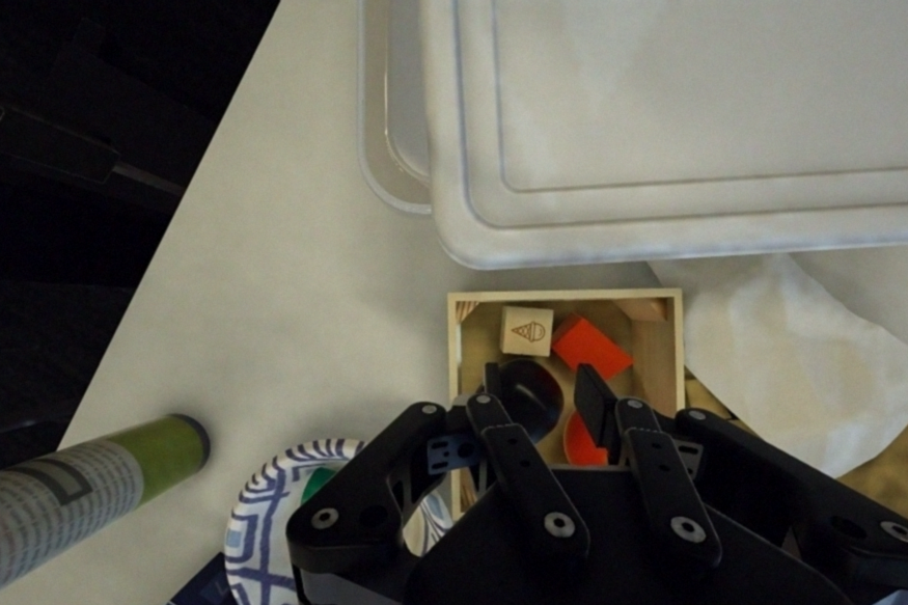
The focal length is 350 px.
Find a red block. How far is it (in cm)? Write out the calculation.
Position in the image: (580, 345)
Opposite edges: (558, 327), (615, 375)
Apparent size = sqrt((615 - 558)^2 + (375 - 327)^2) = 75 px
Physical size ≈ 4.7 cm
Distance = focal length * physical size / apparent size = 350 * 4.7 / 75 = 21.9 cm
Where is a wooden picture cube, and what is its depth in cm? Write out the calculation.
Position in the image: (517, 322)
Opposite edges: (501, 329), (551, 333)
Apparent size = sqrt((551 - 501)^2 + (333 - 329)^2) = 50 px
Physical size ≈ 3.1 cm
Distance = focal length * physical size / apparent size = 350 * 3.1 / 50 = 21.7 cm
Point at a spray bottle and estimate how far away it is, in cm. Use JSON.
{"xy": [10, 543], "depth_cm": 14.4}
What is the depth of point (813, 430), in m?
0.183
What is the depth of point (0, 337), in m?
1.014
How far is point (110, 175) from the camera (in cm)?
79.0
